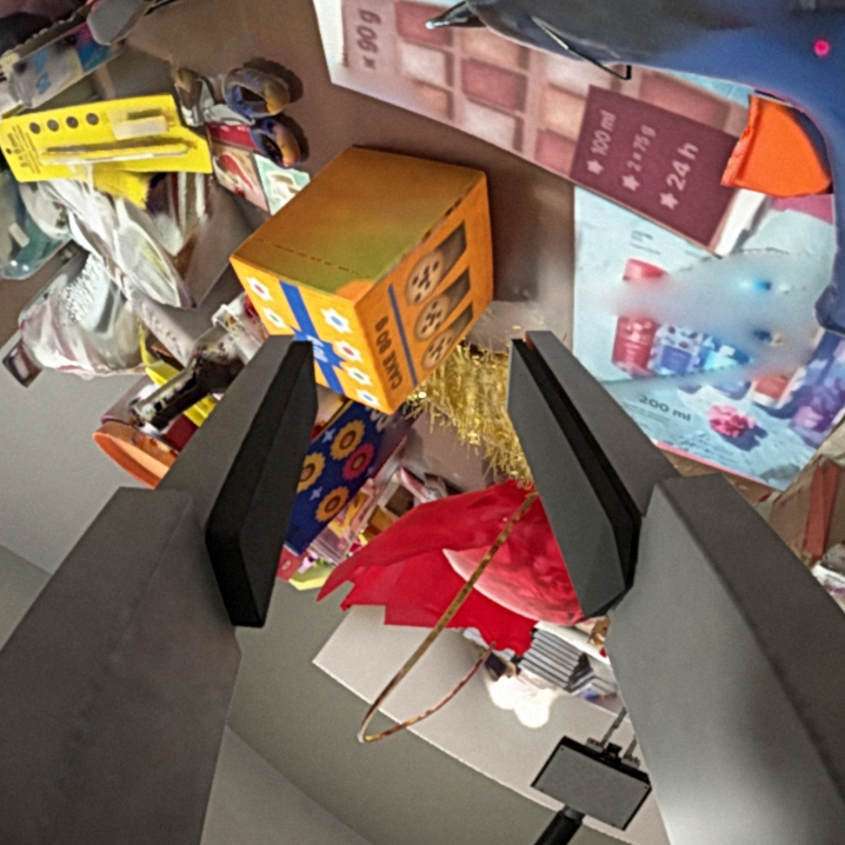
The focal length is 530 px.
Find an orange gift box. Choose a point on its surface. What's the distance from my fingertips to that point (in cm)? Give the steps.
Where the fingertips would meet: at (411, 373), depth ≈ 8.3 cm
Orange gift box: at (438, 290), depth ≈ 26.5 cm
Forward = object depth − fingertip depth = 26.5 − 8.3 = 18.2 cm
Right of the fingertips ≈ 1.4 cm
Down from the fingertips ≈ -3.4 cm
Distance = √(forward² + right² + down²) = √(18.2² + 1.4² + (-3.4)²) = 18.6 cm
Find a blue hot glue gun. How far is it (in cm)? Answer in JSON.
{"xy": [772, 6], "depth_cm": 10.4}
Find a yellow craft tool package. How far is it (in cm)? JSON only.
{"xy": [37, 135], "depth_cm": 34.8}
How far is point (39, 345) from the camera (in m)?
0.52
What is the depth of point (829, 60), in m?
0.11
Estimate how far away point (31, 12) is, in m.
0.29
